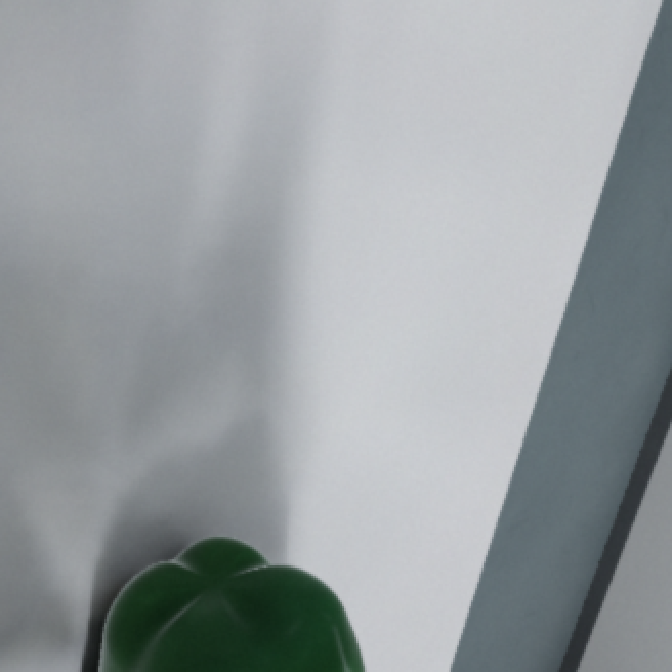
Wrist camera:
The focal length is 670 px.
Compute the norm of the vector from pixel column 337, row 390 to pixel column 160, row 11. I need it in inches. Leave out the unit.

4.6

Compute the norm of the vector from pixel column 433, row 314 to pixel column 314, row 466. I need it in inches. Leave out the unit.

2.6

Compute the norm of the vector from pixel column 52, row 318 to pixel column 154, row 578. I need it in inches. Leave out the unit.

2.5

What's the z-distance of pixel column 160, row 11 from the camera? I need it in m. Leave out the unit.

0.124

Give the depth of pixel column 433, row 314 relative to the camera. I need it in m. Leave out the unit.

0.230

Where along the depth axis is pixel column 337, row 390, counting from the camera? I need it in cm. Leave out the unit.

20.4

